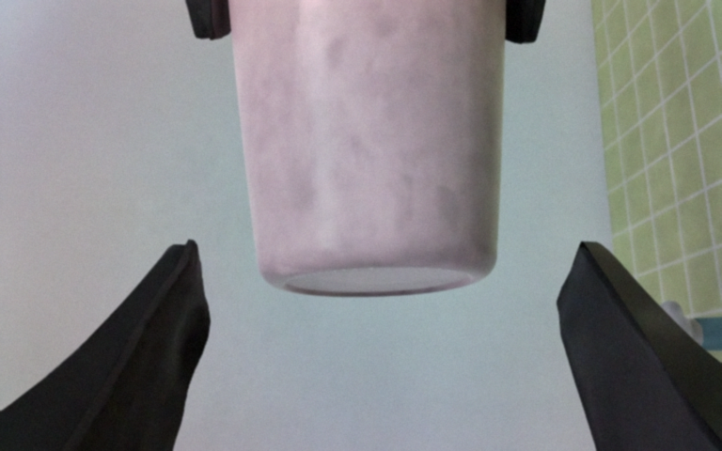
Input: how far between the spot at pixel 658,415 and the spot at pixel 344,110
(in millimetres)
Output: Roughly 79 mm.
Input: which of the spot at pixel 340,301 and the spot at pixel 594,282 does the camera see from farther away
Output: The spot at pixel 340,301 is further away.
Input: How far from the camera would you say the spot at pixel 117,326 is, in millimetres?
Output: About 106 mm from the camera.
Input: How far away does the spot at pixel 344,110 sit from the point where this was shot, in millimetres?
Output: Its depth is about 120 mm.
